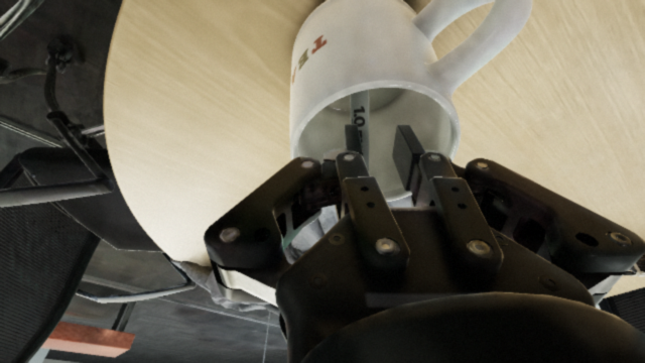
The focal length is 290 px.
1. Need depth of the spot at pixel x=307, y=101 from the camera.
13.7cm
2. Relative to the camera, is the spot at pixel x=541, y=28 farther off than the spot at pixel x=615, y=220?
no
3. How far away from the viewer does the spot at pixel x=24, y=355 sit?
78.9cm
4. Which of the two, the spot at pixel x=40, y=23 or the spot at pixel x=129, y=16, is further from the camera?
the spot at pixel x=40, y=23
